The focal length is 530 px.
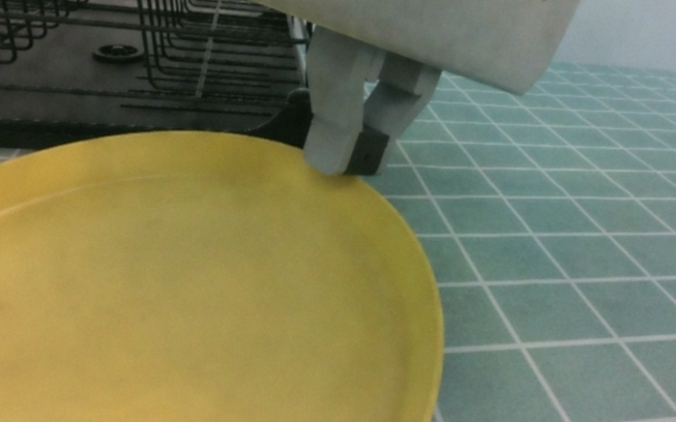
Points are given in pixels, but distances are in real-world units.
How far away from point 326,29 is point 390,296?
0.288ft

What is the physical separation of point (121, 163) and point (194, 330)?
3.60 inches

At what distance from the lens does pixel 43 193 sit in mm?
212

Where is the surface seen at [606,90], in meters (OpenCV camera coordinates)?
(0.293, -0.132, 0.571)

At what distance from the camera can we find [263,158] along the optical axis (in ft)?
0.715

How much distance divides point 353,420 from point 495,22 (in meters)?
0.147

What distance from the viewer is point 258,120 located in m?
0.364

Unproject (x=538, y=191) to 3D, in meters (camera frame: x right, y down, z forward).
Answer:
(0.133, -0.013, 0.349)

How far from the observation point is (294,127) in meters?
0.333

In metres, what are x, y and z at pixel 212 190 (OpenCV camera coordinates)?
(-0.052, -0.008, 0.221)

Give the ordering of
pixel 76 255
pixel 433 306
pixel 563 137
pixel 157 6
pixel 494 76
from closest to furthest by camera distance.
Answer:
pixel 433 306, pixel 76 255, pixel 494 76, pixel 157 6, pixel 563 137

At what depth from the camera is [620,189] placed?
36.6cm

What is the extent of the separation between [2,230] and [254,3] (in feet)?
1.393

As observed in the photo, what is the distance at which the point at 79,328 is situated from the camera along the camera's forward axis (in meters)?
0.167

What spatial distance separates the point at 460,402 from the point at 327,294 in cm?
6.9

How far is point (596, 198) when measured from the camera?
1.151 ft

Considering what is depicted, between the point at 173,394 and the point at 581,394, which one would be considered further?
the point at 581,394

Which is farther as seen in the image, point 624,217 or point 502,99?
point 502,99

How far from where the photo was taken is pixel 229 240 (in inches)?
7.82

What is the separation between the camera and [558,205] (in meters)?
0.336

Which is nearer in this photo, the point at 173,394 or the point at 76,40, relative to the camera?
the point at 173,394

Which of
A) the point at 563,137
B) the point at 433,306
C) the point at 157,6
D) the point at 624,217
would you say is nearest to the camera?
the point at 433,306

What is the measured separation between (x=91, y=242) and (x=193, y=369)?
7.4 cm
